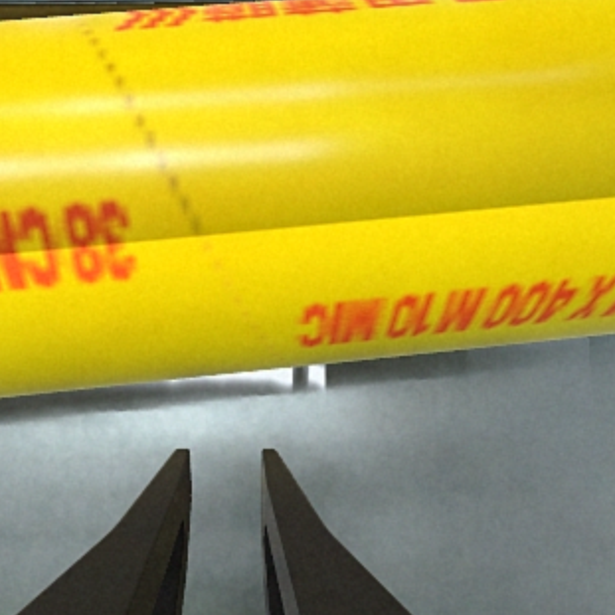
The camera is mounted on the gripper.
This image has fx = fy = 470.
(1) From this vantage point, how far off is the surface at 82,374 in cm?
Solution: Around 9.9 cm.
(2) Depth to the surface at 540,216, please. Answer in cm.
Solution: Around 9.8 cm.
(3) Checking: how far is the surface at 536,329 from my camera right now in cm?
Solution: Around 12.0 cm.
(4) Is the surface at 313,572 nearer the camera than the surface at 523,6, or is it the reverse?
Solution: The surface at 313,572.
